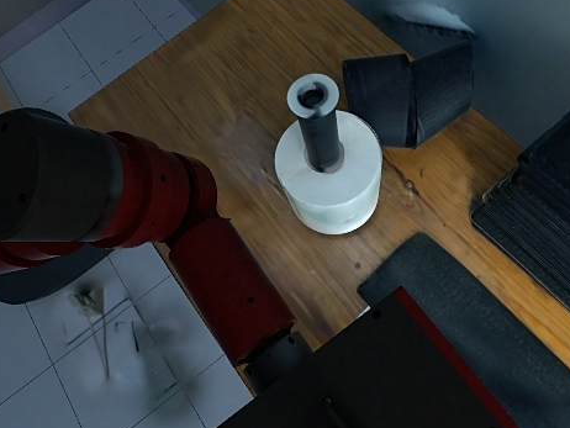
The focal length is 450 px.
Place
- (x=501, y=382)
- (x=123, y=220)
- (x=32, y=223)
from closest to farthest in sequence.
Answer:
1. (x=32, y=223)
2. (x=123, y=220)
3. (x=501, y=382)

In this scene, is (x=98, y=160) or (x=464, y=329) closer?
(x=98, y=160)

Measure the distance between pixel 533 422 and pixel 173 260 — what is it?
0.381m

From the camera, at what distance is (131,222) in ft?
0.757

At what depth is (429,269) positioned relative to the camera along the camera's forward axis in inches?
19.13

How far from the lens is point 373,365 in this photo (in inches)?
8.48

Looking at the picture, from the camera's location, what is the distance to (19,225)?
182 millimetres

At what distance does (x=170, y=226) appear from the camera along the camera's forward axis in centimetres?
25.4

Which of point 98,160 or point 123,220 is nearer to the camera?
point 98,160

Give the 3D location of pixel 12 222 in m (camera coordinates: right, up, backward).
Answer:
(-0.111, -0.003, -0.183)

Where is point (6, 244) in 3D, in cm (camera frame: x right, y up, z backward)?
(-16.0, -1.7, -25.7)

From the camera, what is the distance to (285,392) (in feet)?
0.716

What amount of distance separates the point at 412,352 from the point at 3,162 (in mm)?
202

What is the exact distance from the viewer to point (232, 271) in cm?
24.3

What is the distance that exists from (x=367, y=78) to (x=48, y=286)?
128.2 cm

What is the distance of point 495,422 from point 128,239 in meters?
0.192

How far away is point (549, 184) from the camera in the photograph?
0.356 m
